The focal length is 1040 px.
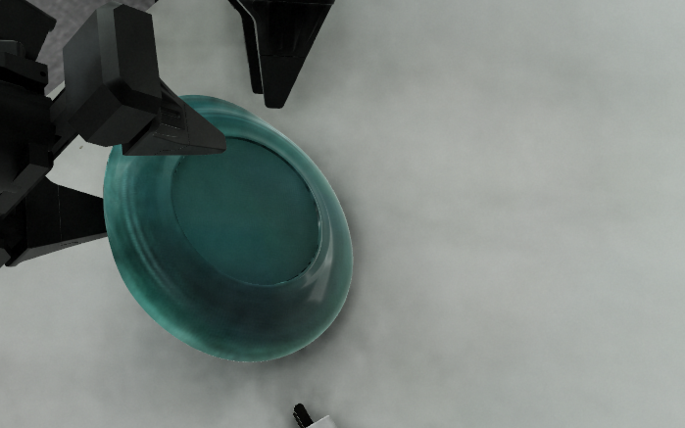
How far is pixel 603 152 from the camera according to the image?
74.6 centimetres

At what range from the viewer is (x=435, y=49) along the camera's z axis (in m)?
0.773

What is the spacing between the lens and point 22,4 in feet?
1.795

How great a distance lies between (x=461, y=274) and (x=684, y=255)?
0.158 m

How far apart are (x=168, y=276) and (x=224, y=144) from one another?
8.6 cm

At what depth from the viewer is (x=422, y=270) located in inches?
27.34

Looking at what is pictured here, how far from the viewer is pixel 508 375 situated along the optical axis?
668mm

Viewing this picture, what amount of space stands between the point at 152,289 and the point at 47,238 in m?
0.065

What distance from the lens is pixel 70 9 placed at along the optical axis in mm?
1666

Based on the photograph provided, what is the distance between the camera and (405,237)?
27.72 inches

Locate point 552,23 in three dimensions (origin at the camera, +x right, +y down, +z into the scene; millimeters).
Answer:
(160, -145, 792)

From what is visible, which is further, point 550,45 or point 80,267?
point 550,45

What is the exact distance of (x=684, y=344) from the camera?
0.687 meters

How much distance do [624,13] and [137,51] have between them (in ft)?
1.486

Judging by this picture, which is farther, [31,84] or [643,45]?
[643,45]

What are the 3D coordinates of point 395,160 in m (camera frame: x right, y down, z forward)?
(0.037, -0.038, 0.729)

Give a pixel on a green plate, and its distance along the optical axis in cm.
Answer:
(238,231), 62.5 cm

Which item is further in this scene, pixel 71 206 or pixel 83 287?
pixel 83 287
